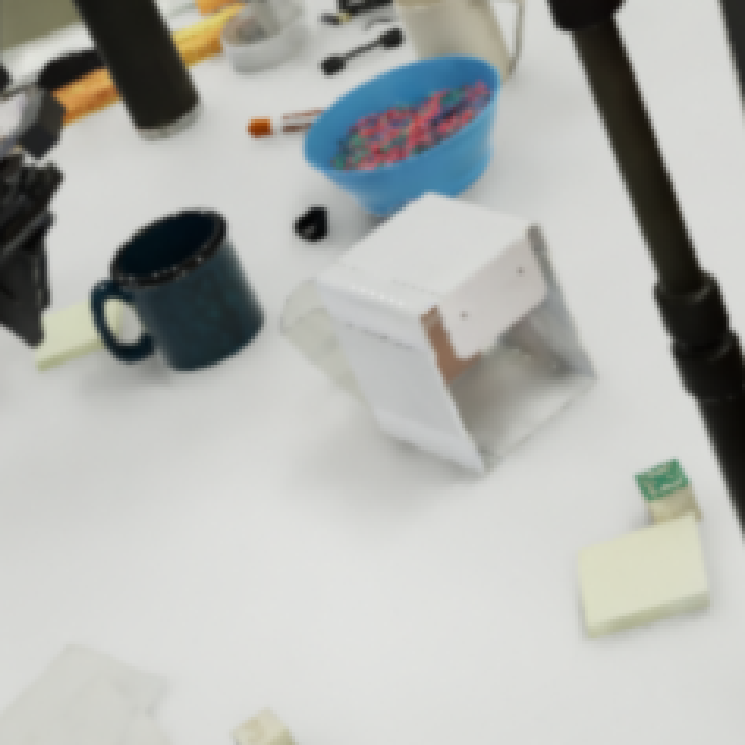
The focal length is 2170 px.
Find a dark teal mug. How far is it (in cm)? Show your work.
Location: (212, 319)
Opposite edges: (97, 330), (244, 267)
Size in the image = √((244 - 97)² + (330 - 267)²) = 160 px
Physical size ≈ 13.1 cm
Depth = focal length · physical size / size in the image = 2170 · 13.1 / 160 = 177.7 cm
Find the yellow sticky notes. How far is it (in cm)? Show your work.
Location: (664, 567)
Opposite edges: (582, 593), (703, 559)
Size in the image = √((703 - 582)² + (593 - 559)²) = 126 px
Physical size ≈ 7.6 cm
Depth = focal length · physical size / size in the image = 2170 · 7.6 / 126 = 130.9 cm
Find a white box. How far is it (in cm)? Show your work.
Location: (463, 347)
Opposite edges: (371, 233), (538, 430)
Size in the image = √((538 - 371)² + (430 - 233)²) = 258 px
Physical size ≈ 18.0 cm
Depth = focal length · physical size / size in the image = 2170 · 18.0 / 258 = 151.4 cm
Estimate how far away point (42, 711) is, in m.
1.481
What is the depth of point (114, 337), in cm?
178.1
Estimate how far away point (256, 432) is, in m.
1.655
